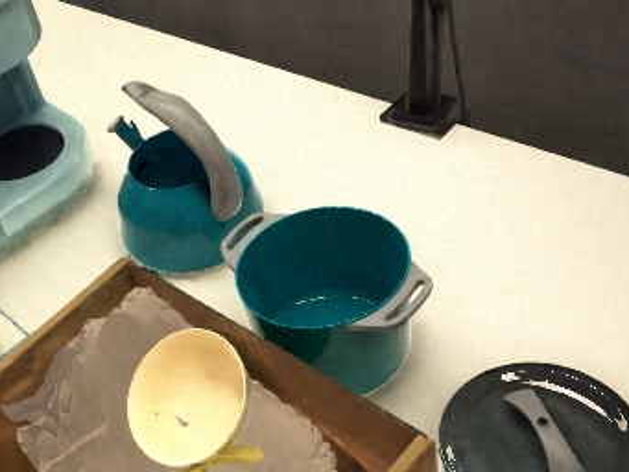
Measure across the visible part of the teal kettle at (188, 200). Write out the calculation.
True span ≈ 13.6 cm
Opposite edges: (177, 96), (197, 270)
Span in pixels = √((197 − 177)² + (270 − 96)²) = 175 px
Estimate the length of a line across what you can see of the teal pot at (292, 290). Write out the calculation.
True span ≈ 13.7 cm
Opposite edges: (237, 226), (411, 329)
Span in pixels = √((411 − 237)² + (329 − 226)²) = 202 px
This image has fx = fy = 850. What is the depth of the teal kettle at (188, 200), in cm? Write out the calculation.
Distance = focal length × true span / span in pixels = 850 × 13.6 / 175 = 66.1 cm
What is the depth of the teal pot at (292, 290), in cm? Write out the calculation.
Distance = focal length × true span / span in pixels = 850 × 13.7 / 202 = 57.6 cm
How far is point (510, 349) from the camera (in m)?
0.575
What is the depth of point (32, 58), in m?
0.981
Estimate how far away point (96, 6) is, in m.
1.451
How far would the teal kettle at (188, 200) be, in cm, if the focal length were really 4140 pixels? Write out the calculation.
Distance = focal length × true span / span in pixels = 4140 × 13.6 / 175 = 321.7 cm
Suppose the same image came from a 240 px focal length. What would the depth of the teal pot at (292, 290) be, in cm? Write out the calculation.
Distance = focal length × true span / span in pixels = 240 × 13.7 / 202 = 16.3 cm
